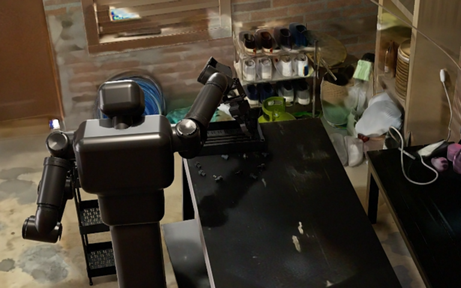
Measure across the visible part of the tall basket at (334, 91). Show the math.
Real span ≈ 23.7 cm
Edges: (320, 91), (360, 86)
Apparent span = √((360 − 320)² + (91 − 86)²) = 40 px
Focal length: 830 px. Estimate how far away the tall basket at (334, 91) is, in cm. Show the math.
Distance = focal length × real span / apparent span = 830 × 23.7 / 40 = 491.8 cm
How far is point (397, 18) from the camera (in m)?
4.536
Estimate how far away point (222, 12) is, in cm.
485.7
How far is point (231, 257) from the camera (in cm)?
302.0
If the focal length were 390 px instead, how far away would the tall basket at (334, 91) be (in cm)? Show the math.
Distance = focal length × real span / apparent span = 390 × 23.7 / 40 = 231.1 cm
